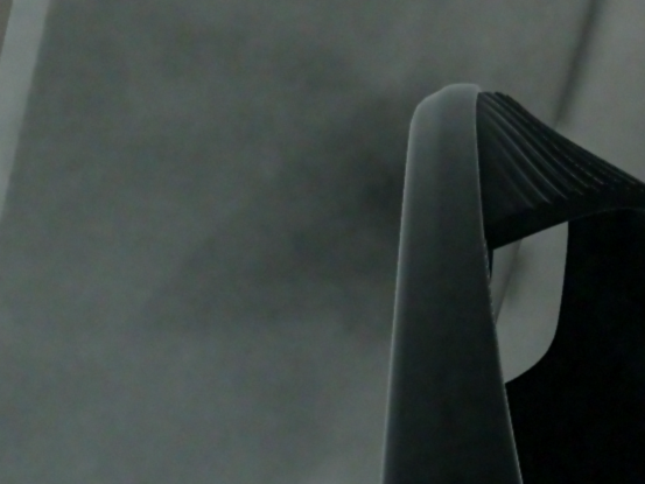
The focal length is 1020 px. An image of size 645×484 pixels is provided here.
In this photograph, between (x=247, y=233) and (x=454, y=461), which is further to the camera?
(x=247, y=233)

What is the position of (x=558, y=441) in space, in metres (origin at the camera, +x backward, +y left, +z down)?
(-0.270, -0.063, 0.054)

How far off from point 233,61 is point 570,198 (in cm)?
9.8

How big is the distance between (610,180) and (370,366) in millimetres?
160

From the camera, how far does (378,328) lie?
1.101 ft

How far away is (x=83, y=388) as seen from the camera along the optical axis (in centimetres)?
24.4

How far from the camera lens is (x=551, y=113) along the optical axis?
38.4cm

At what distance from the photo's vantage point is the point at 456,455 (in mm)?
121

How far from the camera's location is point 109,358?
24.7cm

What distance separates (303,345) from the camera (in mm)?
306

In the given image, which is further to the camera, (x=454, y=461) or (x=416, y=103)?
(x=416, y=103)

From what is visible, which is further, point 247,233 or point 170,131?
point 247,233

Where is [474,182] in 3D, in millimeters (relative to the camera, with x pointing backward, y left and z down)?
(-194, -29, -11)

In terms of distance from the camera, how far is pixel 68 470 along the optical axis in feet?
0.814

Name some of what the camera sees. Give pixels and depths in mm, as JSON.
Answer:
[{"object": "black slipper", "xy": [593, 444], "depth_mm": 262}]

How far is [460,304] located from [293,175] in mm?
131

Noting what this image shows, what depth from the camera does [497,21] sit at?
1.097 ft

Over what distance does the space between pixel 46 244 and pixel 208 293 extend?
54mm
